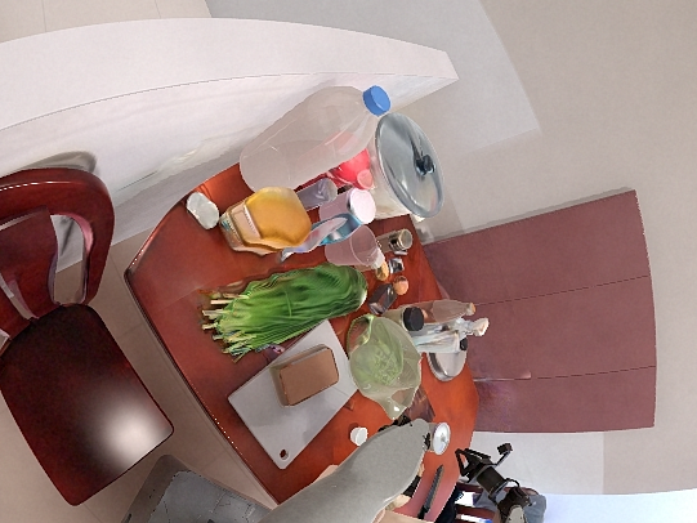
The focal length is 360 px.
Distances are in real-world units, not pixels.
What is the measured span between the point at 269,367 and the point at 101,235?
0.393 metres

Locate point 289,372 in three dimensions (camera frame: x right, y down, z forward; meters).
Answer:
(-0.116, 0.217, 0.667)

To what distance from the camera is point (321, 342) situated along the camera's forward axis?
0.773 metres

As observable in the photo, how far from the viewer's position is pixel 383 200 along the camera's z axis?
87.0cm

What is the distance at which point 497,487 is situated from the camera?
28.00 inches

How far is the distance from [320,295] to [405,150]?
0.412 m

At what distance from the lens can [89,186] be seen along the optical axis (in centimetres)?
36.0

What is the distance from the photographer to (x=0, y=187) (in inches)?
10.28

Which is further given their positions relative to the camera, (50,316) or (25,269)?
(50,316)

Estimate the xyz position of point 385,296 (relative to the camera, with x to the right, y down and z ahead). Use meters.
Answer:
(0.096, 0.091, 0.909)

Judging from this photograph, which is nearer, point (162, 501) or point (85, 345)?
point (85, 345)

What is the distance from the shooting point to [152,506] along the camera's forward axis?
0.802 metres

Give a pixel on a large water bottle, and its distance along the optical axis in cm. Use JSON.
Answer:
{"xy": [308, 128], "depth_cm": 55.4}

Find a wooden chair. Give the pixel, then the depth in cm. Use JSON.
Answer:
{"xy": [35, 374], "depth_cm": 55.6}

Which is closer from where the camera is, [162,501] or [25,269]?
[25,269]

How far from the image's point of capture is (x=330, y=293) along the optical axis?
2.572ft

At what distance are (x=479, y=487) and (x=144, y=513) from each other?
1492 mm

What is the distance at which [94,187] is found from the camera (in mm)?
368

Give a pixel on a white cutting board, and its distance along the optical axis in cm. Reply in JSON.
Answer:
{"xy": [251, 403], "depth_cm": 62.1}

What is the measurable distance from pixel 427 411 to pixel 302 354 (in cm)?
52.0
